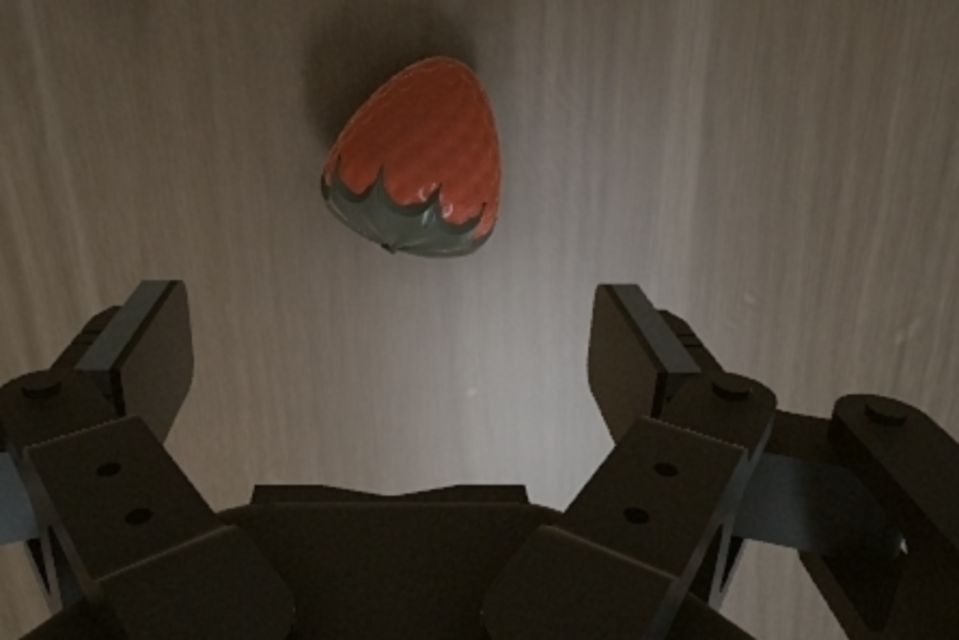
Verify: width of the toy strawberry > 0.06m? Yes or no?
no

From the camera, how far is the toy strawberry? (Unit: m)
0.18

